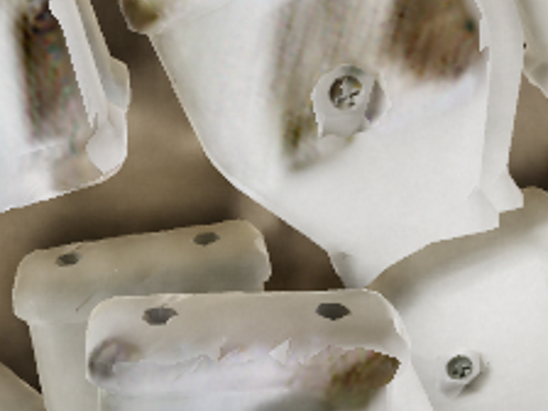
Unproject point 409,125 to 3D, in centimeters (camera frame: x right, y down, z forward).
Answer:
(1.5, -0.9, 12.1)

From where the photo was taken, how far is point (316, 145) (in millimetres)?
120

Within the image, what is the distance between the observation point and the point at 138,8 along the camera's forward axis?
0.11 metres

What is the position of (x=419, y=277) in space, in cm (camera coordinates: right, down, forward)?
(2.1, 1.0, 15.0)

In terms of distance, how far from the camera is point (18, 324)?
161 mm

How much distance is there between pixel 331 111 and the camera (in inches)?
4.77

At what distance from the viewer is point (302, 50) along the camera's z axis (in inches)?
4.57

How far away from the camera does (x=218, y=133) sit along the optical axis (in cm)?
11.9

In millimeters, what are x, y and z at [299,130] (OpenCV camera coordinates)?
(3, -8, 119)

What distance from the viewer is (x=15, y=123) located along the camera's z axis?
0.12 m

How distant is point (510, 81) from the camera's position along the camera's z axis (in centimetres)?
13.7

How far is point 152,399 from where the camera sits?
0.376 ft
